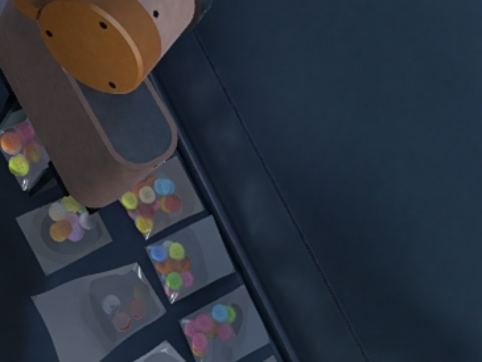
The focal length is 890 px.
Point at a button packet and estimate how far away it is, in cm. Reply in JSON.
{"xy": [205, 256], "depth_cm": 74.1}
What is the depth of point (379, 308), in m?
0.65
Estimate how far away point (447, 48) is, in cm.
54.2
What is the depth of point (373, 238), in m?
0.64
